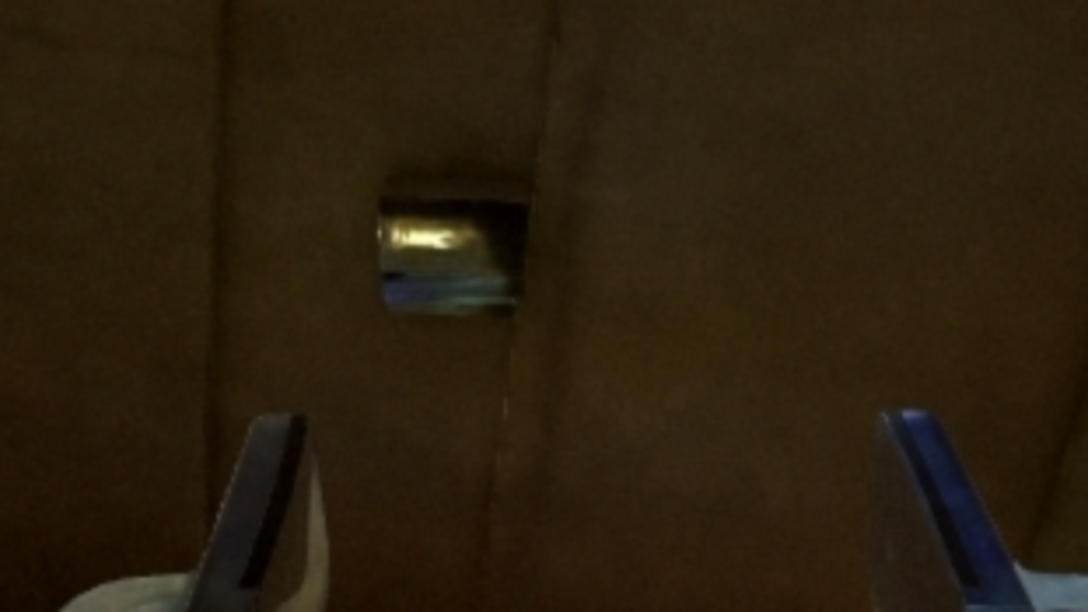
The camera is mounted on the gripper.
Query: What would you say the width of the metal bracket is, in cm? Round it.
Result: 4 cm
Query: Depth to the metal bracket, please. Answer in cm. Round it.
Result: 43 cm
